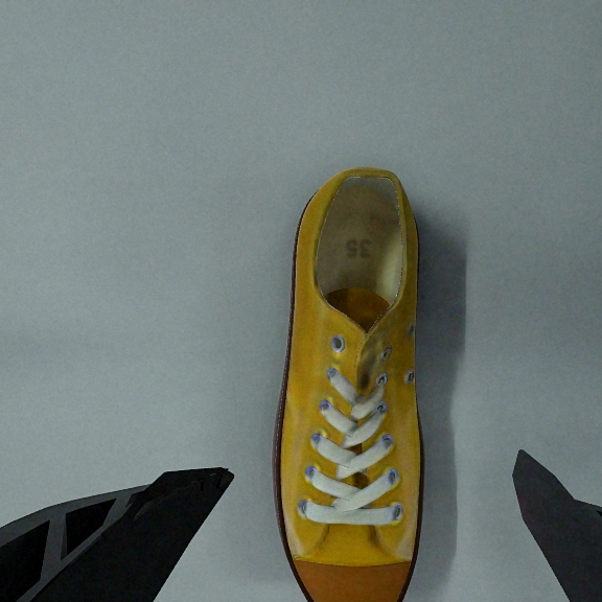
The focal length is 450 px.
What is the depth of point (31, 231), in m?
0.247
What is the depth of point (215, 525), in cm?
26.7
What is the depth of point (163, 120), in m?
0.246
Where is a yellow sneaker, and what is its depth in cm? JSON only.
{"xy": [328, 478], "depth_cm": 21.3}
